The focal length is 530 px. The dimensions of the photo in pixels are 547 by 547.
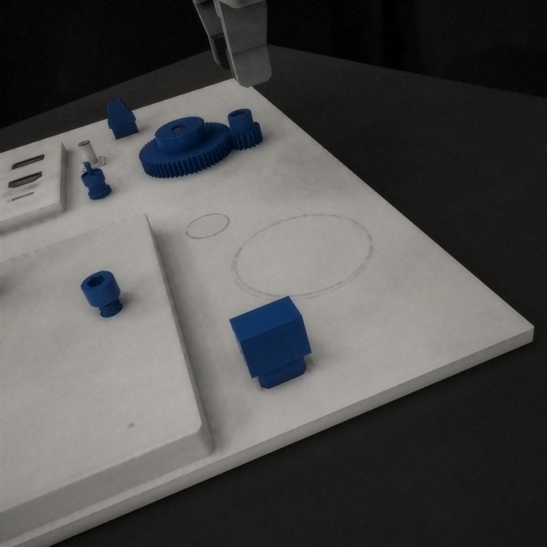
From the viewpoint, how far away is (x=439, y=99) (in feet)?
1.197

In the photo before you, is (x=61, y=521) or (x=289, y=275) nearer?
(x=61, y=521)

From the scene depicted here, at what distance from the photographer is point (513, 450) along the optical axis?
0.153 m

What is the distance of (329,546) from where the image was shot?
0.468 ft

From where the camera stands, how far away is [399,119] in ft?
1.156

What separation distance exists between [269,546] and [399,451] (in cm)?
4.7

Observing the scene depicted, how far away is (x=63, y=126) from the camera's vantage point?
505 millimetres

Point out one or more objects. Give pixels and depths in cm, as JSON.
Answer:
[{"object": "small blue gear", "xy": [245, 136], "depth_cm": 34.3}, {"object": "blue block", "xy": [121, 114], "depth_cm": 40.8}, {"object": "large blue gear", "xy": [170, 147], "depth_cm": 34.0}, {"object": "stepped blue cylinder", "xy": [99, 188], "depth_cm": 33.3}, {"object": "small blue screw", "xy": [104, 289], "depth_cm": 20.1}]

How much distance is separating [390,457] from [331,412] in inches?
0.85

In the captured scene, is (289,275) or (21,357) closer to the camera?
(21,357)

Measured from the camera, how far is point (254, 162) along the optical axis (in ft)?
1.078

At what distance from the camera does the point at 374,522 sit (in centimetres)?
14.5

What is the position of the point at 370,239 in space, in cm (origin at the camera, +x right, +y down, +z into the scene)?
(4.3, -1.5, 23.7)

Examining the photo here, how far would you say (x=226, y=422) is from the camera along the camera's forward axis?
17.3 centimetres

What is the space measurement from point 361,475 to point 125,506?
0.071 meters

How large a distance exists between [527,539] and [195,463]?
92 millimetres

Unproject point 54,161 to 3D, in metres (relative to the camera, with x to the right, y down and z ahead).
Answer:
(-0.157, -0.081, 0.384)

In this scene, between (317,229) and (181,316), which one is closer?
(181,316)
